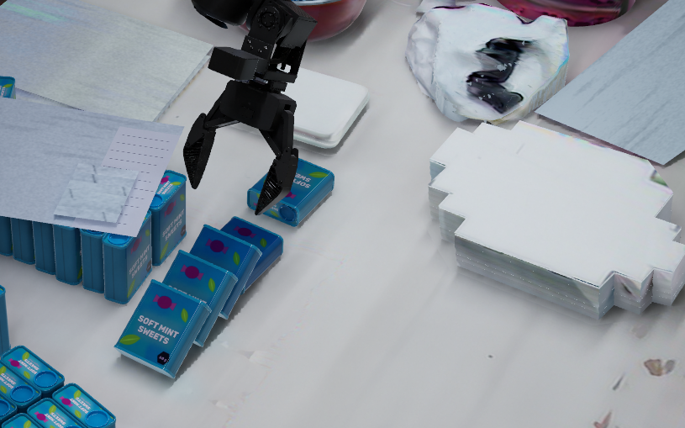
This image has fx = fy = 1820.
Q1. Okay, how far behind the spot at (30, 200) does the holographic sheets at (56, 44) sit? Roughly is fine. Spell it out.
A1. forty-five centimetres

Q2. Okay, how far behind the spot at (144, 334) does the white plastic bag at (525, 68) sit? Roughly is fine. Spell it out.
A2. forty-nine centimetres

Q3. Okay, how far behind the spot at (139, 226) does the spot at (47, 45) sit? Roughly is fine. Spell it out.
A3. forty-seven centimetres

Q4. For this image, is the spot at (91, 34) less than 640 centimetres away from the camera?
A4. yes

